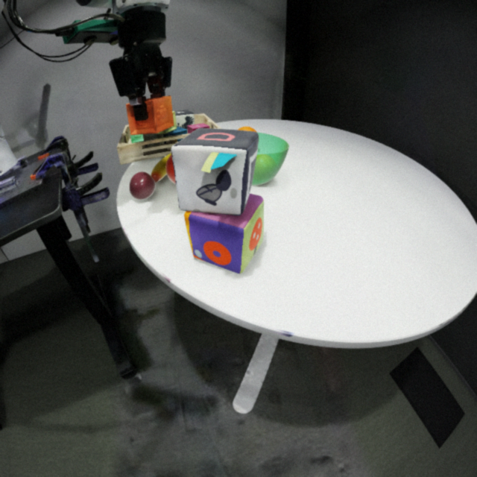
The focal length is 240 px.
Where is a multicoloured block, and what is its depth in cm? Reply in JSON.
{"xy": [230, 252], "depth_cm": 28.4}
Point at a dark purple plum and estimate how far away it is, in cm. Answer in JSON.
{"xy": [143, 191], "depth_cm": 42.0}
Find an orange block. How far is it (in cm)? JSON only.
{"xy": [157, 105], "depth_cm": 31.5}
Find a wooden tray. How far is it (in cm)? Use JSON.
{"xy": [135, 152], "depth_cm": 58.1}
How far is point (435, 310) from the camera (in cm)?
25.1
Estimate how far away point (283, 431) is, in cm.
67.7
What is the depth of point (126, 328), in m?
0.99
